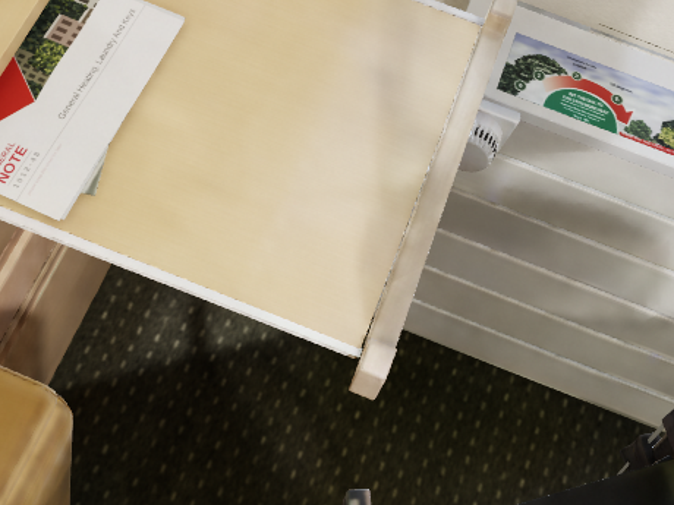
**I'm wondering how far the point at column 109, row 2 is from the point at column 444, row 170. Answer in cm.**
30.1

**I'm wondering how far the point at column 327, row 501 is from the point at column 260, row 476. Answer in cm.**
8.8

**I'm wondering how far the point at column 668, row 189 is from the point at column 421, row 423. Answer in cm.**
57.8

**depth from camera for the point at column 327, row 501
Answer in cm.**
157.7

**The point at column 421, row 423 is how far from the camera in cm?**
165.3

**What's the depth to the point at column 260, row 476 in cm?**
157.7

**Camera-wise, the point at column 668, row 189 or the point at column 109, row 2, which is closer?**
point at column 109, row 2

